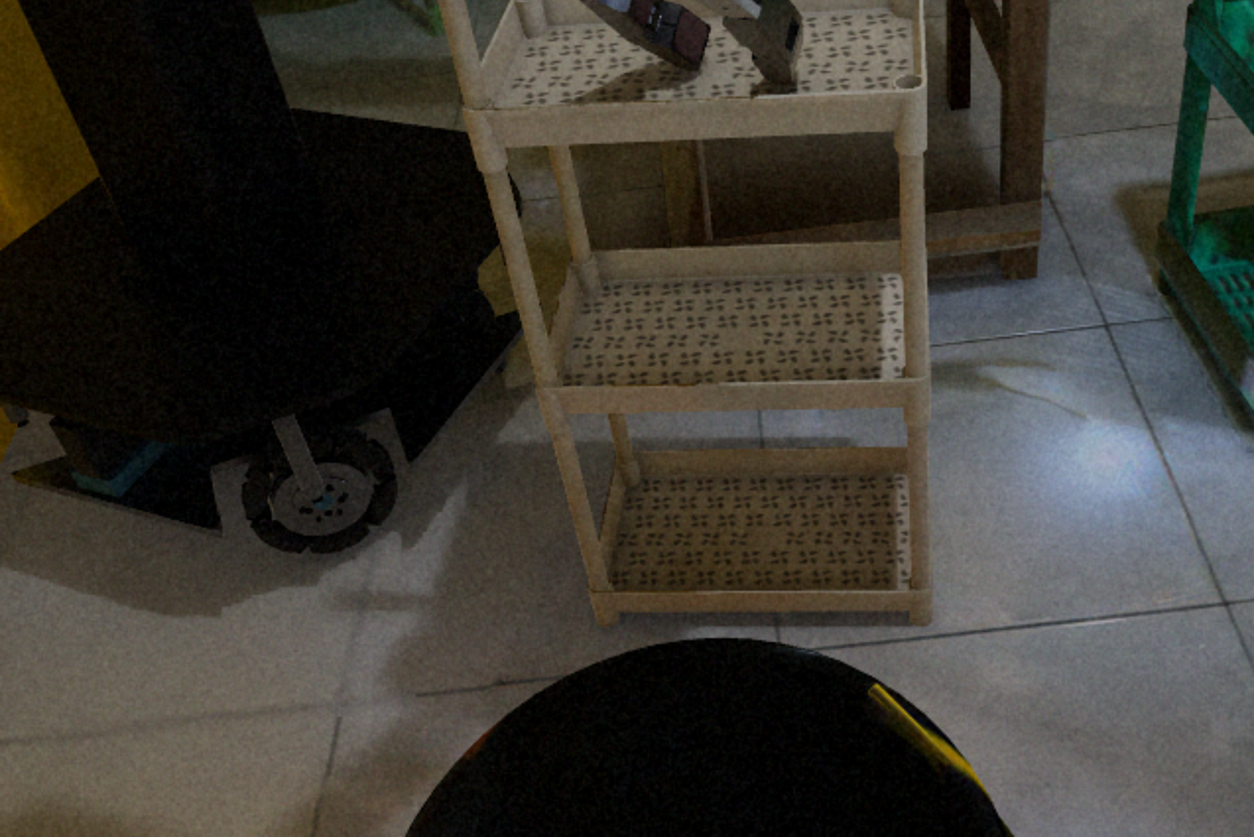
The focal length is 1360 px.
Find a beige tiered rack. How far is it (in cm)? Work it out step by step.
Position in the image: (760, 308)
Edges: (535, 388), (930, 383)
Size in pixels = √((930 - 535)² + (388 - 383)²) = 395 px
Actual size ≈ 31.7 cm
Depth = focal length × actual size / size in pixels = 1360 × 31.7 / 395 = 109.1 cm
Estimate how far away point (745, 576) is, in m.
1.302
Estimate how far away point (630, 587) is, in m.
1.304
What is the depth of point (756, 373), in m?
1.137
